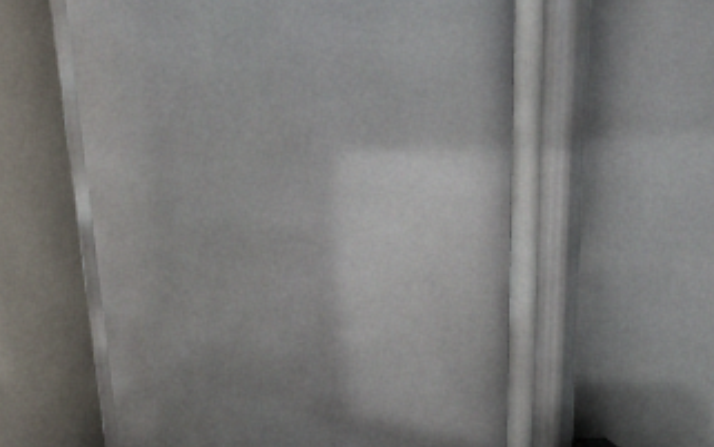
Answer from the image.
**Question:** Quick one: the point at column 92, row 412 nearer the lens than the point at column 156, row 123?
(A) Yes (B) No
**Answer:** B

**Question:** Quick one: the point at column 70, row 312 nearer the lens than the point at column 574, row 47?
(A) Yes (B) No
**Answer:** B

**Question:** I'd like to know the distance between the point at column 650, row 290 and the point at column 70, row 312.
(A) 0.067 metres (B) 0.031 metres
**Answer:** A

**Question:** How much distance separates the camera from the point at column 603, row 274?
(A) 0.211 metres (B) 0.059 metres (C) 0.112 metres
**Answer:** C

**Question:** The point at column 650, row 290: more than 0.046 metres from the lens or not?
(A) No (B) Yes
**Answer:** B

